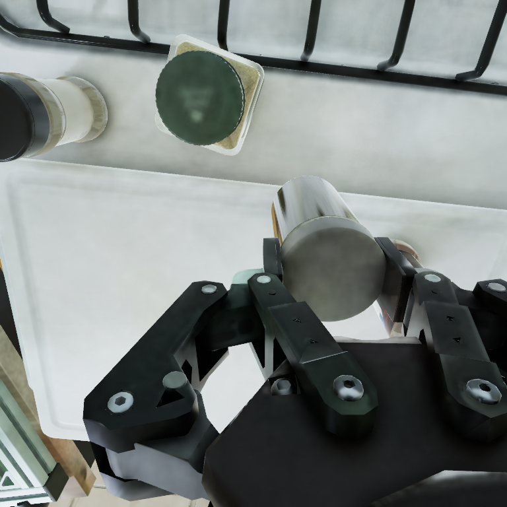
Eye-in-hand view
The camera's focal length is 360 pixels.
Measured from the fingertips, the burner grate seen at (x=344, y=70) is 16.5 cm away.
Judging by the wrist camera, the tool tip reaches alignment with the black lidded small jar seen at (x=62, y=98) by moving up.
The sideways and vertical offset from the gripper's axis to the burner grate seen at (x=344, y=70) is 3.3 cm right and 8.2 cm up.
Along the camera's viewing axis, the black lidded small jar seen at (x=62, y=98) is 22.2 cm out.
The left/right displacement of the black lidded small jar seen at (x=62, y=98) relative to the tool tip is 15.1 cm left.
